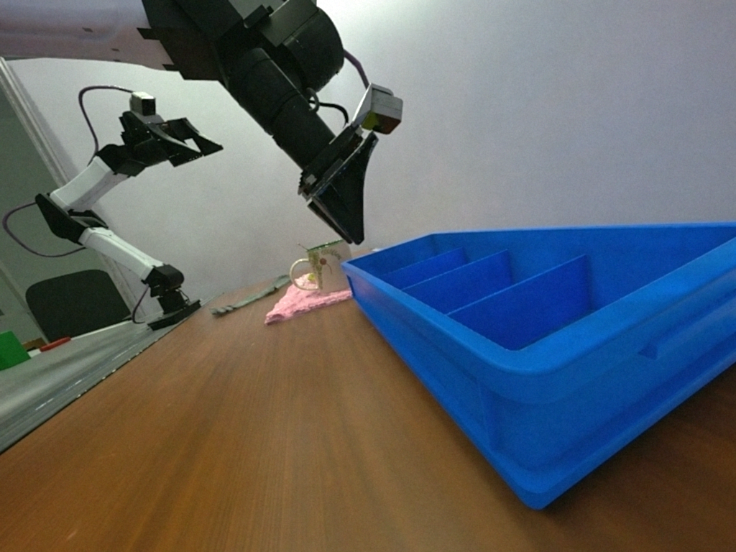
Q1. Measure the mug at (326, 271) to the pink folded towel at (305, 303), straight line. I need it in centimeters. A rough figure will do. Answer in JSON.
A1. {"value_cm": 8}

Q2. So how far away from us is the pink folded towel at (305, 303) in this picture (centimeters)? A rough figure will do. Answer in JSON.
A2. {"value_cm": 47}

Q3. Which is closer to the camera if you compare the grey sock at (280, 282) and point (650, 359)? Answer in JSON.
A3. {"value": "point (650, 359)"}

Q4. I want to know how far the mug at (326, 271) is from the camera. I need it in centimeters. A rough figure will do. Answer in JSON.
A4. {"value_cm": 49}

Q5. Distance of the blue compartment box at (515, 323) from the lens (centimeters)? A rough figure will do. Answer in JSON.
A5. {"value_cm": 19}

Q6. What's the range from the camera to point (578, 180) (centimeters)? A rough figure will do. Answer in JSON.
A6. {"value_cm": 27}

